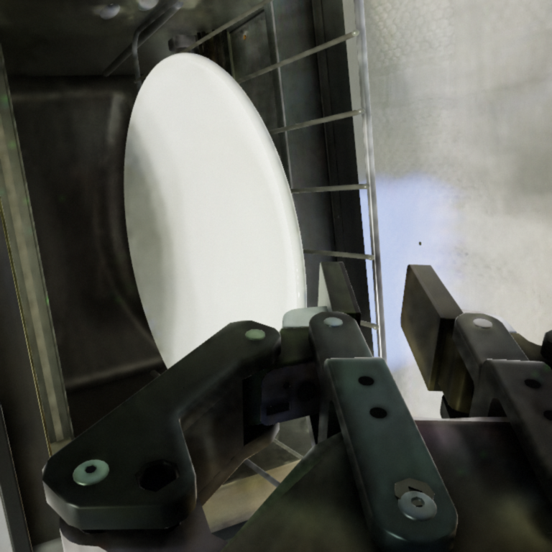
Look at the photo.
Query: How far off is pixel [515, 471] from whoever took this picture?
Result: 8.6 cm
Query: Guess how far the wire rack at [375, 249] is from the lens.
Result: 18.4 cm
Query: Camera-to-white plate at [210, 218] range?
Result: 26.5 cm
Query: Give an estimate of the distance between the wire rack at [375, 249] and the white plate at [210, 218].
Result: 10.6 cm
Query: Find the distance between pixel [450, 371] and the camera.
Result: 13.2 cm
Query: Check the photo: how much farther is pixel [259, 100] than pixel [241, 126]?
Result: 12.1 cm
